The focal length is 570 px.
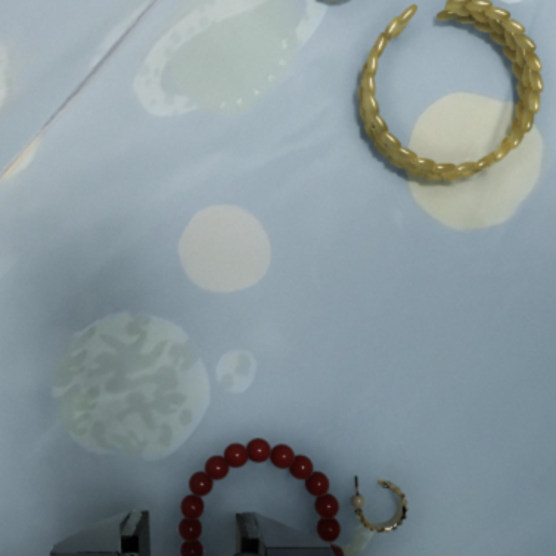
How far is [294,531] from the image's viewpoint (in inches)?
5.32

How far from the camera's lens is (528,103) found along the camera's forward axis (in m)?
0.205

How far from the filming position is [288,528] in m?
0.139

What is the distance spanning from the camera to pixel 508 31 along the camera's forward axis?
0.206 meters
